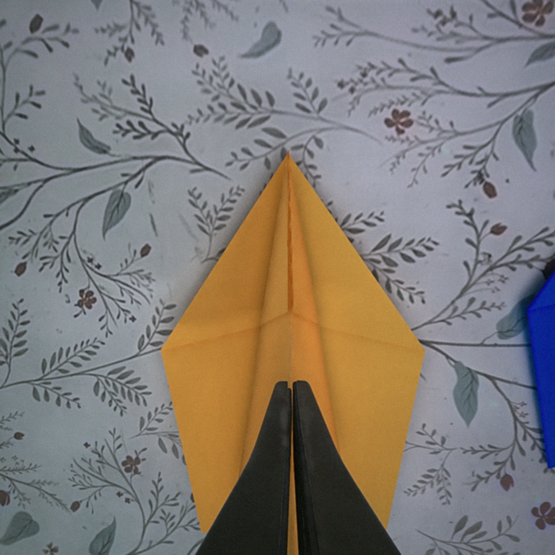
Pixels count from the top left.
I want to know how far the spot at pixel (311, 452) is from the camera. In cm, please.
6
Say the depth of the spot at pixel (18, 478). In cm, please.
17
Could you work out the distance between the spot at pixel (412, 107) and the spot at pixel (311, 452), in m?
0.18
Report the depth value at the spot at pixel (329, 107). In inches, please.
6
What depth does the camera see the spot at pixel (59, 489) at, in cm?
17
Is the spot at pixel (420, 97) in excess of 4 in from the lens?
yes
